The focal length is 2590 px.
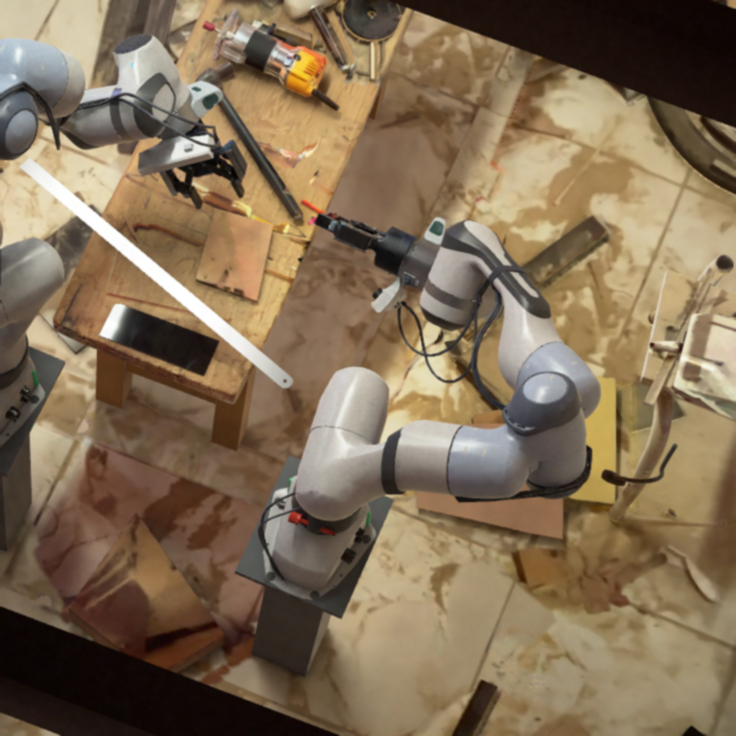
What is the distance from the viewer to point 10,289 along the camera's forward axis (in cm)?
406.2

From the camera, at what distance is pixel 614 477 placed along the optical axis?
15.948ft

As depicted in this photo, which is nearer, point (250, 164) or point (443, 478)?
point (443, 478)

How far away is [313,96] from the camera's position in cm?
465.3

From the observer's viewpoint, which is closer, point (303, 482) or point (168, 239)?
point (303, 482)

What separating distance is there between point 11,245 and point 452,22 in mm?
1708

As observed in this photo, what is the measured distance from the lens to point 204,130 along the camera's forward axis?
171.87 inches

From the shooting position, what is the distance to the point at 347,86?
15.438ft

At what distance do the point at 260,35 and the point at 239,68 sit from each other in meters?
0.083

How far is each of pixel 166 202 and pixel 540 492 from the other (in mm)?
973

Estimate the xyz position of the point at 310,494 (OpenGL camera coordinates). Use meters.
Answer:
(-0.088, -0.196, -3.989)

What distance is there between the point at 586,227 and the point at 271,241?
93.2 cm

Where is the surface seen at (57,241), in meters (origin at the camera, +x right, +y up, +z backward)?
(-0.617, 0.251, -5.150)

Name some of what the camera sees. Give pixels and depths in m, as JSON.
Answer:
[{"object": "yellow trim router", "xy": [272, 58], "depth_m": 4.644}, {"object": "grey-brown bar", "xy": [545, 266], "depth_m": 5.216}, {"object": "wooden board", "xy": [230, 268], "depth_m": 4.519}, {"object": "mallet", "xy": [333, 45], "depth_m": 4.709}, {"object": "long metal ruler", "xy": [264, 367], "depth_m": 4.461}]

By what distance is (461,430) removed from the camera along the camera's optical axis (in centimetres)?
397.0

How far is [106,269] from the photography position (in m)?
4.506

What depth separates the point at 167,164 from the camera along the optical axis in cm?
429.7

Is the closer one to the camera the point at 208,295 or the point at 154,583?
the point at 208,295
